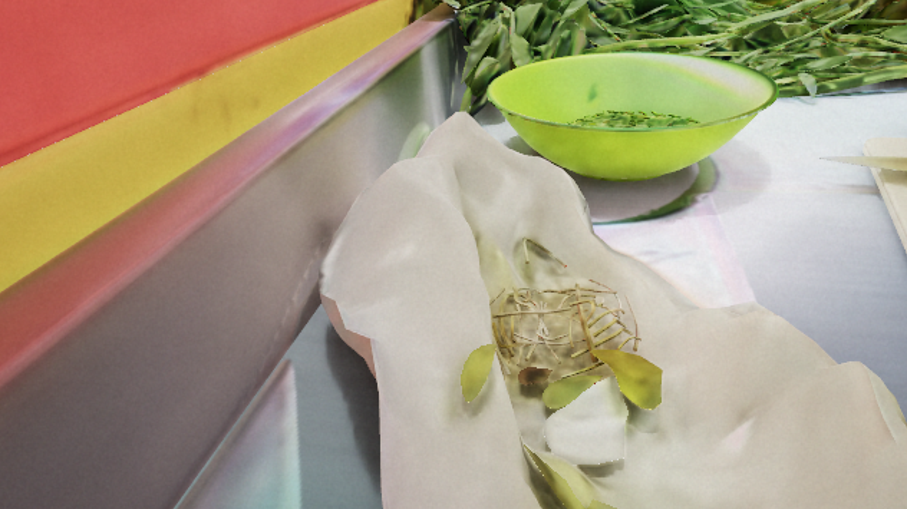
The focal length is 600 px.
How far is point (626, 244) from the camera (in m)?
0.330
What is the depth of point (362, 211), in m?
0.280
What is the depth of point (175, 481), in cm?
20.6
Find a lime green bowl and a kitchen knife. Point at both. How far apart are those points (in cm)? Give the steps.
Lime green bowl: at (718, 88), depth ≈ 42.8 cm
Kitchen knife: at (893, 161), depth ≈ 35.0 cm
Difference in the image plane ≈ 8.6 cm
Depth difference = 42.8 - 35.0 = 7.8 cm
Distance = √(difference in the image plane² + depth difference²) = √(8.6² + 7.8²) = 11.6 cm
